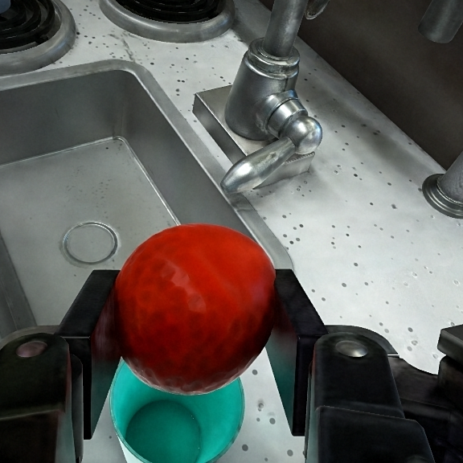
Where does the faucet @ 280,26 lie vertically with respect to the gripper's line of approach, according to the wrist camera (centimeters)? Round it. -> Up by 9 centimetres
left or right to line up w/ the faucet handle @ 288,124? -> Right
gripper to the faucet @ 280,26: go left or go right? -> Right
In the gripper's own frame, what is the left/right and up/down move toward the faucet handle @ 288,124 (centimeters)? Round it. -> Right by 6 centimetres; up by 3 centimetres
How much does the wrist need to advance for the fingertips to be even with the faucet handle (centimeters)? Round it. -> ~19 centimetres
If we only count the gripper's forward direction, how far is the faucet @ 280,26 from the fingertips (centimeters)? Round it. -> ~18 centimetres
